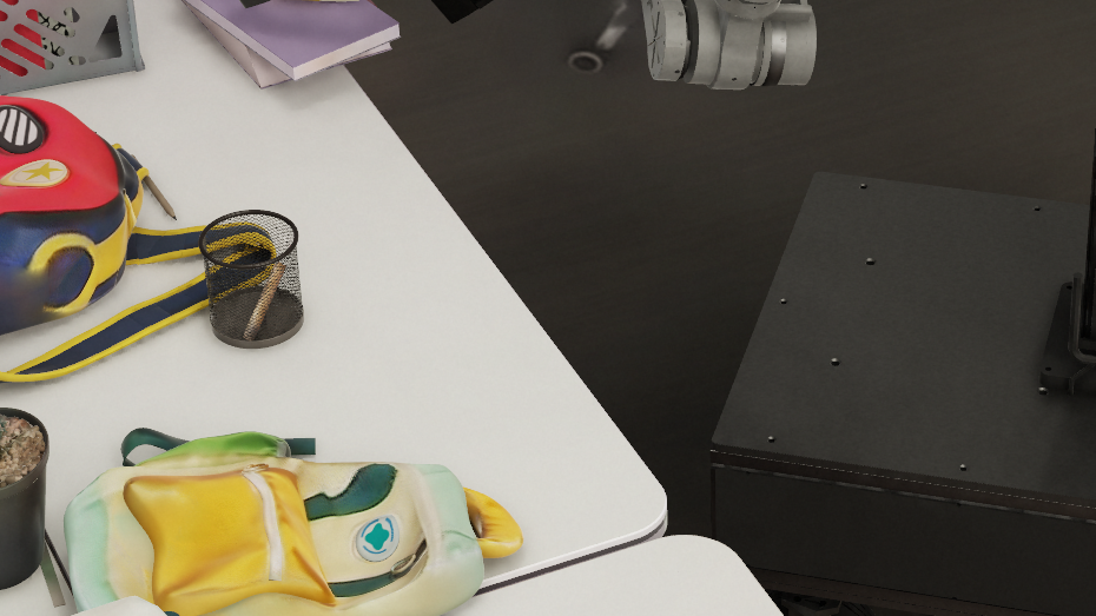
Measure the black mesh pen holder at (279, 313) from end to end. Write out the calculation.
Real size ≈ 12.9 cm
Opposite edges: (246, 209), (255, 348)
Apparent size = sqrt((255 - 246)^2 + (348 - 209)^2) = 139 px
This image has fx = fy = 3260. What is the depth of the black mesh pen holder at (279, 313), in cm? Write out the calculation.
Depth = focal length * real size / apparent size = 3260 * 12.9 / 139 = 302.5 cm
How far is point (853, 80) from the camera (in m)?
4.64
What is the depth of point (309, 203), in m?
3.17
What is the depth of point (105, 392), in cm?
294.0
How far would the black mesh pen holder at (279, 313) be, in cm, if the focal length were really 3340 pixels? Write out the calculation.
Depth = focal length * real size / apparent size = 3340 * 12.9 / 139 = 310.0 cm
